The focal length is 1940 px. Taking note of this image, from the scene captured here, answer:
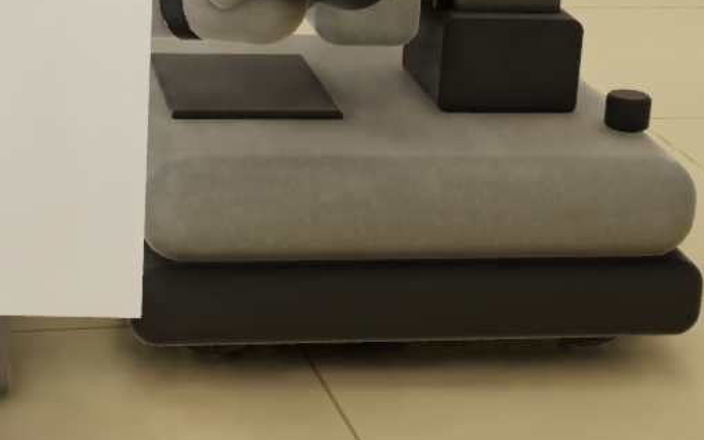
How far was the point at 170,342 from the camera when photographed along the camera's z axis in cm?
156.9

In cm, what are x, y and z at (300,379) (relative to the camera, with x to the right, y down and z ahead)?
(-4.3, 13.3, 162.9)

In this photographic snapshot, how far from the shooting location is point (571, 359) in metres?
1.709

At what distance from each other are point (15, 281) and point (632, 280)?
532mm

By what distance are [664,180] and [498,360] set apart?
0.217 metres

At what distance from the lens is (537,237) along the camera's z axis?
63.25 inches

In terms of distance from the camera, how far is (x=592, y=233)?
1.615 m

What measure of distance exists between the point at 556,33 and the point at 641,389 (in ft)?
1.051

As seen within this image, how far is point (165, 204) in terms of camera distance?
5.045 feet

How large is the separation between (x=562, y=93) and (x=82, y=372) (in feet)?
1.614

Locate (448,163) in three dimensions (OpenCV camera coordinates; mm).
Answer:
(79, -46, 1593)

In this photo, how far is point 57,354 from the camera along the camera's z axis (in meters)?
1.645

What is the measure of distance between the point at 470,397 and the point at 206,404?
0.220 m

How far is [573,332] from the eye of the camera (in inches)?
64.49

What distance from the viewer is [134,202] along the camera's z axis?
1.385 metres

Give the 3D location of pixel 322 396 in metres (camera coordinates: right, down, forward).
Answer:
(-0.024, 0.144, 1.601)

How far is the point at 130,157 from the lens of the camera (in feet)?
4.505
